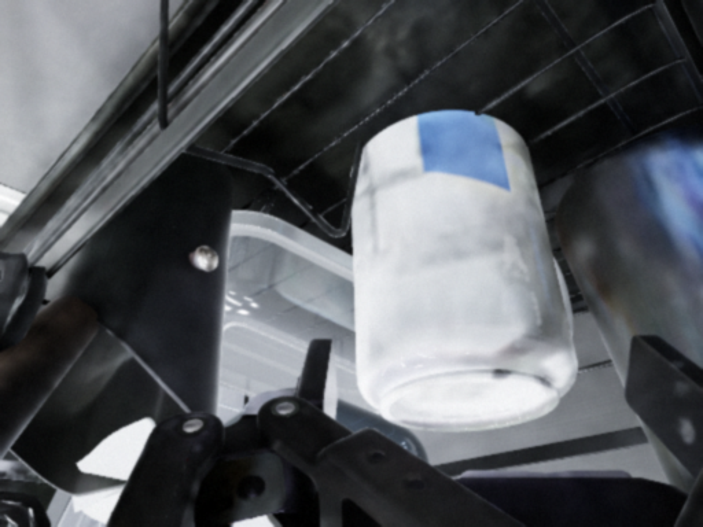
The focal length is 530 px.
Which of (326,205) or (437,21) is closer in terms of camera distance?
(437,21)

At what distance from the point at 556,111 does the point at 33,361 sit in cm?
21.8

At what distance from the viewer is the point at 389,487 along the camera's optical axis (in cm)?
8.0

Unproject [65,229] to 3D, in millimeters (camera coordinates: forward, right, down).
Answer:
(190, -103, -12)

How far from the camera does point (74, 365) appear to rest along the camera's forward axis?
0.849 feet

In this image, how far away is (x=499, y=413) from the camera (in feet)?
0.62

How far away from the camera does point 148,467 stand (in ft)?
0.30

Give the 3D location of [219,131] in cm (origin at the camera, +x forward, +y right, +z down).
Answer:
(23.6, -6.0, -6.0)

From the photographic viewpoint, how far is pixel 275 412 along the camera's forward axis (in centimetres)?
11.0

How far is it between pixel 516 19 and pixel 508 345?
0.12 meters

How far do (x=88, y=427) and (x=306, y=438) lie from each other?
0.19 metres

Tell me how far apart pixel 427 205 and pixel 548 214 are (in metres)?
0.15

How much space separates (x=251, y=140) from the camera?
0.794 ft

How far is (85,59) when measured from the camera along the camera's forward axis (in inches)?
9.01

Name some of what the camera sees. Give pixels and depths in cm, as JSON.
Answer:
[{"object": "black wire dish rack", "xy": [224, 85], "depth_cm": 8.8}, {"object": "white mug", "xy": [435, 183], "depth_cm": 17.6}]

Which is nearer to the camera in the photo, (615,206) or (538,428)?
(615,206)

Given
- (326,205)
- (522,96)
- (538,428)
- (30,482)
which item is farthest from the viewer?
(30,482)

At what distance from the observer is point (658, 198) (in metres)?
0.19
